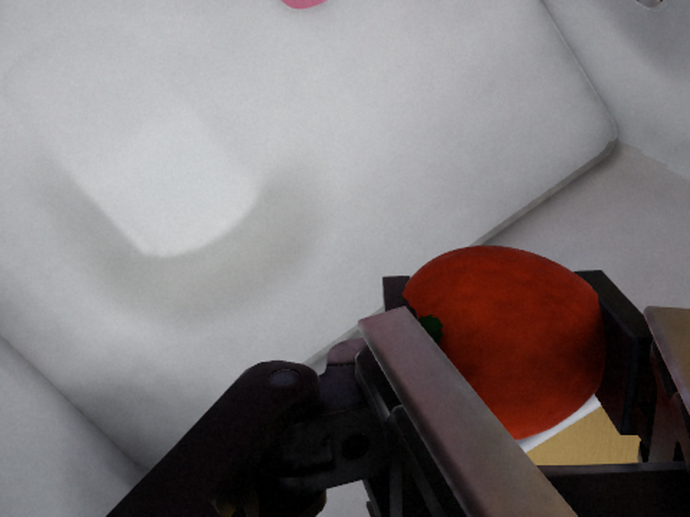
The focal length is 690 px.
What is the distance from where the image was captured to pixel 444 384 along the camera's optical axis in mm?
98

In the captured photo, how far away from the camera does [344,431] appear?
11.9 cm

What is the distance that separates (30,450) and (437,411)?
0.347m

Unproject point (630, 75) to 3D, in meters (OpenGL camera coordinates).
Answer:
(0.129, 0.083, -0.310)

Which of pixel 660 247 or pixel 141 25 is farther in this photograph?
pixel 141 25

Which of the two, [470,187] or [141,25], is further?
[470,187]

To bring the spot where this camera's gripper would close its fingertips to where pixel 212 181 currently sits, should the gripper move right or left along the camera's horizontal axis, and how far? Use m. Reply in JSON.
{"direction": "left", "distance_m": 0.109}

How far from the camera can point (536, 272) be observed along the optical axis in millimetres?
142

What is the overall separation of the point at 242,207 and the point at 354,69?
97mm

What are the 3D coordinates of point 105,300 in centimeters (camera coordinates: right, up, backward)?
(-13.9, -2.5, -40.1)

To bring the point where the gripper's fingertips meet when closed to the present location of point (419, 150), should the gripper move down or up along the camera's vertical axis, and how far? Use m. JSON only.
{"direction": "up", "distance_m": 0.072}

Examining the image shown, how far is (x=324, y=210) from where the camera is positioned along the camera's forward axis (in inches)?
15.16

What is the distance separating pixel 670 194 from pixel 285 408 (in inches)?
10.28

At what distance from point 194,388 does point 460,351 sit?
31.2 centimetres

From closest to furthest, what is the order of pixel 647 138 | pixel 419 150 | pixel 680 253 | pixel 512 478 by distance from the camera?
1. pixel 512 478
2. pixel 680 253
3. pixel 647 138
4. pixel 419 150

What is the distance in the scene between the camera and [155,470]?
96 millimetres

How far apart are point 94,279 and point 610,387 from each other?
0.323 m

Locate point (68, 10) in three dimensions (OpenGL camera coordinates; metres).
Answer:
(-0.139, 0.125, -0.348)

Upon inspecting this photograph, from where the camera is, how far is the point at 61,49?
13.93 inches

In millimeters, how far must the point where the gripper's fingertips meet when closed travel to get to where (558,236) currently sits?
192

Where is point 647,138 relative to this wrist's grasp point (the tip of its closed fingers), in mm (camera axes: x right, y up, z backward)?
(114, 72, -170)

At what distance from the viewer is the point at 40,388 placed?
0.409 meters

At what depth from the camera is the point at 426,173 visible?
0.379 meters

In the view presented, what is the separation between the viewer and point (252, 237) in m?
0.390

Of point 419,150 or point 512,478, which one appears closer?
point 512,478

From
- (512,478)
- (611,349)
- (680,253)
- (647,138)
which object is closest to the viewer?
(512,478)

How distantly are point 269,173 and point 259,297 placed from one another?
75 millimetres
